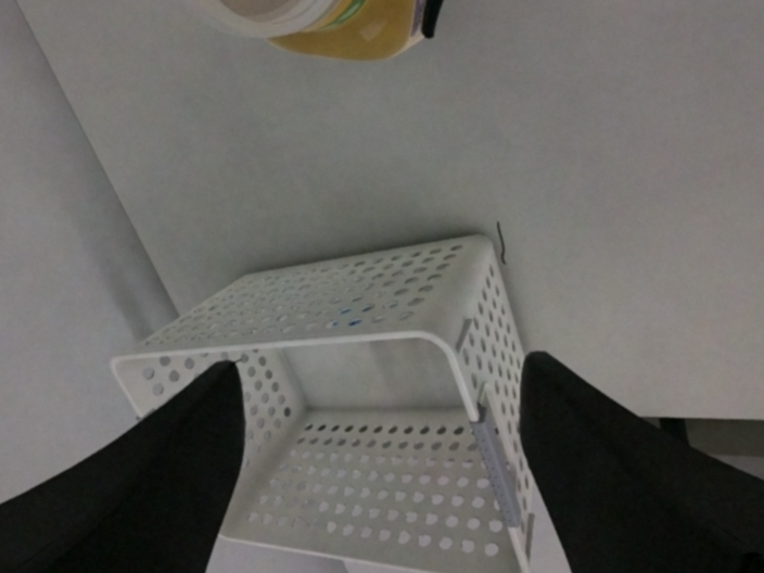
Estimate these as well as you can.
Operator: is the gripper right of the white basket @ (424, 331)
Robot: No
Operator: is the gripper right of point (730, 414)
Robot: No
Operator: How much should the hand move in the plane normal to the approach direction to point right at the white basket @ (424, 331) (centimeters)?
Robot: 2.1 cm right; 4.3 cm down.
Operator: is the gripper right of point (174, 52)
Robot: Yes
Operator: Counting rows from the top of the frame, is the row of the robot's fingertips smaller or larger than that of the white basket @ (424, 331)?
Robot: Larger.
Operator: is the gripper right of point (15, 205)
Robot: Yes
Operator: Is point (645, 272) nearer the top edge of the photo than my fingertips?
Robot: Yes.
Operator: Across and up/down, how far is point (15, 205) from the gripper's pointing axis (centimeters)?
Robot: 28.6 cm left; 3.4 cm down.
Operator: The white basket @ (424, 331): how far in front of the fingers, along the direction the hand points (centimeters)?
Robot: 10.2 cm.
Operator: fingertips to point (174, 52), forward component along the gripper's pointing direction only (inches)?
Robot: Approximately 12.4 in.
